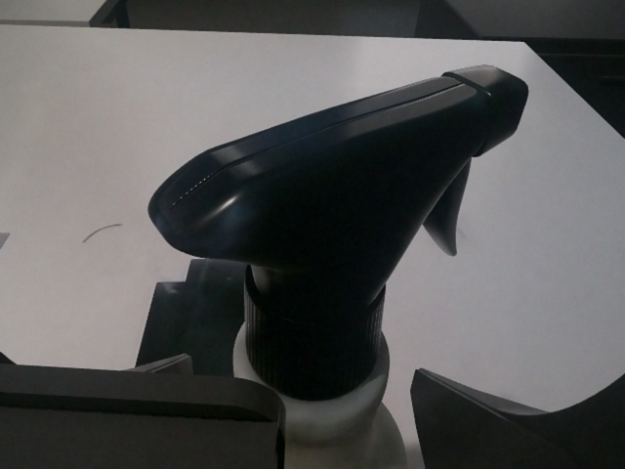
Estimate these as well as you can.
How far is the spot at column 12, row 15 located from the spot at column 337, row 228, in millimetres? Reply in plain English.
From the spot at column 12, row 15 to the spot at column 337, row 228 it is 1010 millimeters.
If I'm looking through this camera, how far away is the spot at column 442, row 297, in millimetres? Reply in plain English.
The camera is separated from the spot at column 442, row 297 by 391 millimeters.
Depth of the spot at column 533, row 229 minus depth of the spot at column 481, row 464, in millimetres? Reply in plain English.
The front-to-back separation from the spot at column 481, row 464 back to the spot at column 533, row 229 is 360 millimeters.
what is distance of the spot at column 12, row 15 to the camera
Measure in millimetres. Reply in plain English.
Measured from the camera, the spot at column 12, row 15 is 854 millimeters away.
